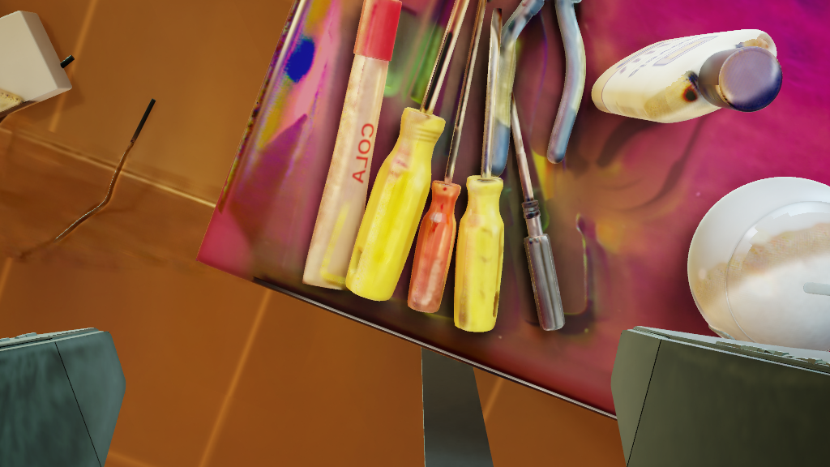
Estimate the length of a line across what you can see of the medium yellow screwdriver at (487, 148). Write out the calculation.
True size ≈ 18.8 cm
Edge pixels: (473, 331), (498, 8)
Size in the image = √((498 − 473)² + (331 − 8)²) = 324 px
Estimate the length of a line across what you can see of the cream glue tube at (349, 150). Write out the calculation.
True size ≈ 14.1 cm
Edge pixels: (326, 287), (366, 56)
Size in the image = √((366 − 326)² + (287 − 56)²) = 234 px
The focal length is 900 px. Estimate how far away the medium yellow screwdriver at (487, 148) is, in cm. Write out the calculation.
Distance = focal length × true size / size in the image = 900 × 18.8 / 324 = 52.2 cm
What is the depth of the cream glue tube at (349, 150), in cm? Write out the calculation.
Distance = focal length × true size / size in the image = 900 × 14.1 / 234 = 54.2 cm
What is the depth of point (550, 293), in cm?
54.0
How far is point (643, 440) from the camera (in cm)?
11.4
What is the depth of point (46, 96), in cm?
135.0
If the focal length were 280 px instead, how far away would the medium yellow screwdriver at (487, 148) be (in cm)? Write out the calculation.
Distance = focal length × true size / size in the image = 280 × 18.8 / 324 = 16.2 cm
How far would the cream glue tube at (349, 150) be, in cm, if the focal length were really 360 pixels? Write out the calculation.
Distance = focal length × true size / size in the image = 360 × 14.1 / 234 = 21.7 cm
